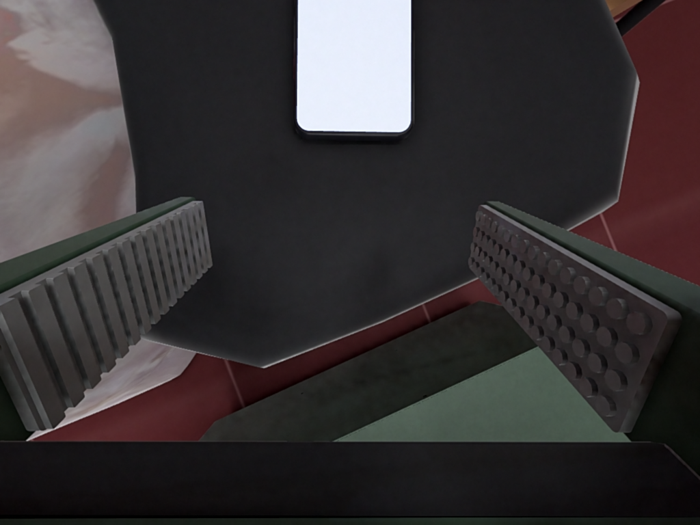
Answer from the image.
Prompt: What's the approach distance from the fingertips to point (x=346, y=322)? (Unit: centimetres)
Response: roughly 5.9 centimetres

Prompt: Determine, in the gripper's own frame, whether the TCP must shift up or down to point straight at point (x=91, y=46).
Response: up

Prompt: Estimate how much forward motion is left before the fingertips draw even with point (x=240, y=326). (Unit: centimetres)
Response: roughly 5.2 centimetres

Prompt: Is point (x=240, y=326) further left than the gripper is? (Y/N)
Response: Y

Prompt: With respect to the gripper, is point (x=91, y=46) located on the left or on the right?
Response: left

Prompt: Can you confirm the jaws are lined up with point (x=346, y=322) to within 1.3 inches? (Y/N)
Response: N

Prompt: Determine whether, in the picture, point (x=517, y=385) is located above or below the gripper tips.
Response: below

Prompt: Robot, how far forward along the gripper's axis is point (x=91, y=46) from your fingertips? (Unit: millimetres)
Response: roughly 180 millimetres

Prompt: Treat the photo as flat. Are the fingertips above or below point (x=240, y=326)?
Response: above

